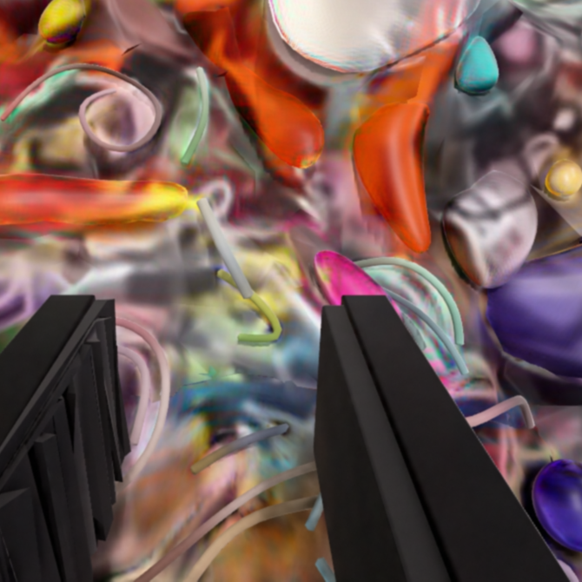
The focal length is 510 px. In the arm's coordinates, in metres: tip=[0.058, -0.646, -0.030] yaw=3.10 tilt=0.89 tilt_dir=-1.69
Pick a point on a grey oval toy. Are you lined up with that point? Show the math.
Grey oval toy: pixel (505, 208)
Going straight down, the gripper lands at: (209, 438)
Offset right in the picture: about 0.083 m
Offset up in the picture: about 0.063 m
Picture right, in the arm's axes = (cos(yaw), sin(yaw)) = (cos(3.10), sin(3.10)) = (-0.999, 0.042)
Picture up, in the arm's axes = (-sin(yaw), cos(yaw)) = (-0.042, -0.999)
Move = offset right * picture right + offset up * picture up = 0.083 * (-0.999, 0.042) + 0.063 * (-0.042, -0.999) = (-0.086, -0.059) m
New position = tip + move = (0.058, -0.646) + (-0.086, -0.059) = (-0.028, -0.705) m
Length of the move = sqrt((-0.086)^2 + (-0.059)^2) = 0.104 m
Lined up (within 0.02 m)? 0.104 >= 0.02, so no
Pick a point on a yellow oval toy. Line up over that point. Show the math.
Yellow oval toy: pixel (56, 20)
Going straight down, the gripper lands at: (209, 438)
Offset right in the picture: about -0.050 m
Offset up in the picture: about 0.111 m
Picture right, in the arm's axes = (cos(yaw), sin(yaw)) = (cos(3.10), sin(3.10)) = (-0.999, 0.042)
Picture up, in the arm's axes = (-sin(yaw), cos(yaw)) = (-0.042, -0.999)
Move = offset right * picture right + offset up * picture up = -0.050 * (-0.999, 0.042) + 0.111 * (-0.042, -0.999) = (0.045, -0.113) m
New position = tip + move = (0.058, -0.646) + (0.045, -0.113) = (0.103, -0.759) m
Length of the move = sqrt(0.045^2 + (-0.113)^2) = 0.122 m
Lined up to begin with (within 0.02 m)? 0.122 >= 0.02, so no
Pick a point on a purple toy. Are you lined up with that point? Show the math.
Purple toy: pixel (571, 305)
Going straight down, the gripper lands at: (209, 438)
Offset right in the picture: about 0.098 m
Offset up in the picture: about 0.035 m
Picture right, in the arm's axes = (cos(yaw), sin(yaw)) = (cos(3.10), sin(3.10)) = (-0.999, 0.042)
Picture up, in the arm's axes = (-sin(yaw), cos(yaw)) = (-0.042, -0.999)
Move = offset right * picture right + offset up * picture up = 0.098 * (-0.999, 0.042) + 0.035 * (-0.042, -0.999) = (-0.099, -0.031) m
New position = tip + move = (0.058, -0.646) + (-0.099, -0.031) = (-0.041, -0.677) m
Length of the move = sqrt((-0.099)^2 + (-0.031)^2) = 0.104 m
Lined up (within 0.02 m)? 0.104 >= 0.02, so no
